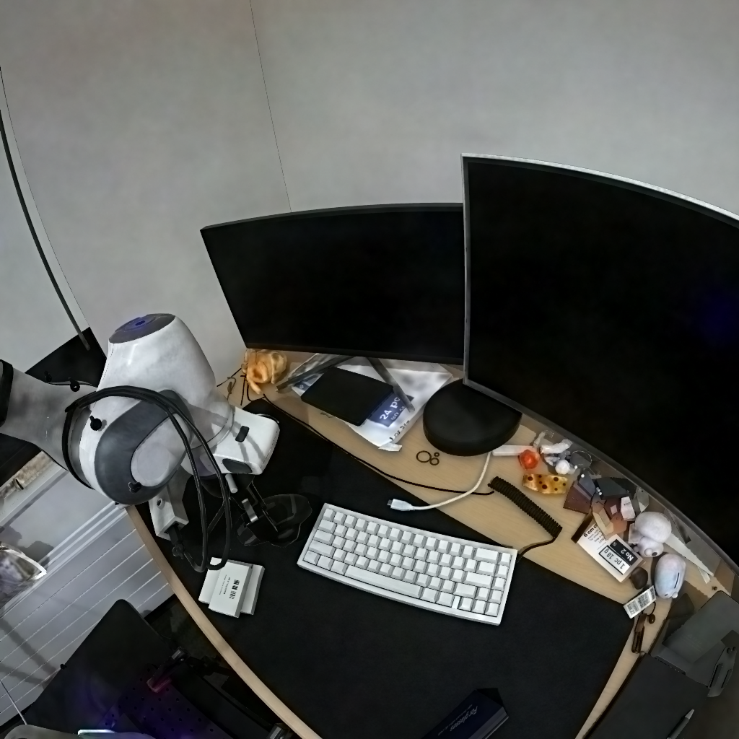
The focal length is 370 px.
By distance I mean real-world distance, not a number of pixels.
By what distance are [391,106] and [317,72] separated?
0.803ft

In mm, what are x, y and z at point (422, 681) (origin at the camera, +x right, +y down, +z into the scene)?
(71, 420, 374)

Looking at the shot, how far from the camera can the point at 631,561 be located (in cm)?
43.2

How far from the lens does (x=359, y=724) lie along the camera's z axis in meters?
0.33

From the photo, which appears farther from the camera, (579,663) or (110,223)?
(110,223)

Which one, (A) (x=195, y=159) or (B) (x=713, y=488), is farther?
(A) (x=195, y=159)

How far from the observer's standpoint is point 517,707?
0.32 metres

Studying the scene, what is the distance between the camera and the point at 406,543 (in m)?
0.52

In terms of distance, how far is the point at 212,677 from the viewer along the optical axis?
0.90 meters

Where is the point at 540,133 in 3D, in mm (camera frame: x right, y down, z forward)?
(303, -418, 518)

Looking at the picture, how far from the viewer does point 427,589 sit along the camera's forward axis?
18.08 inches

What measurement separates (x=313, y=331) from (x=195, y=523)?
1.498ft

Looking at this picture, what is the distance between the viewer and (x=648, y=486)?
437mm

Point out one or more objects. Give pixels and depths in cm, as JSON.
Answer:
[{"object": "white keyboard", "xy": [487, 579], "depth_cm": 45.2}, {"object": "smaller black monitor", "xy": [276, 291], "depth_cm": 72.3}, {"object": "dark grey gadget", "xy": [683, 646], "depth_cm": 28.6}]

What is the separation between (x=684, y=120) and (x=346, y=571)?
34.43 inches

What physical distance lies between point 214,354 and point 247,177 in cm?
53.7

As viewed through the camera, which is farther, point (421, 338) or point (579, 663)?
point (421, 338)

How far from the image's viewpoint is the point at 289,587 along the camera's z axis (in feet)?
1.67
